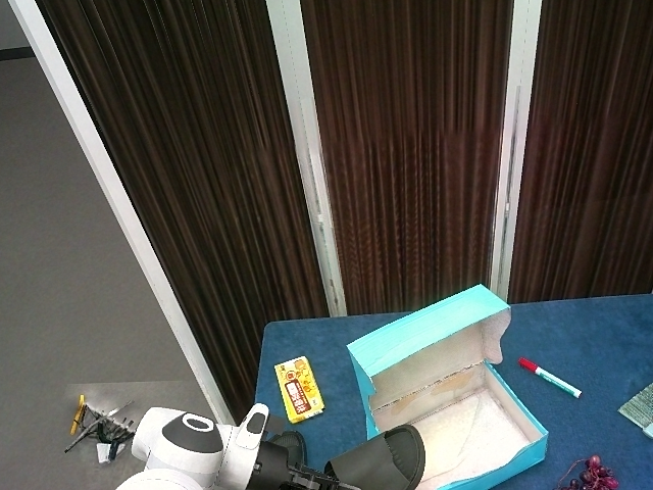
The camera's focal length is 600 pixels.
Along the camera's viewing axis, the surface at (384, 425) is 1.2m out.
Comparing the yellow box at (302, 401) with the surface at (408, 319), the object at greater depth is the yellow box at (302, 401).
The surface at (466, 409) has a depth from the camera of 1.3m.
The distance between the lens and the surface at (586, 370) is 1.3m.
The surface at (503, 412) appears at a camera distance of 1.2m.
The surface at (394, 422) is at a depth of 1.2m.
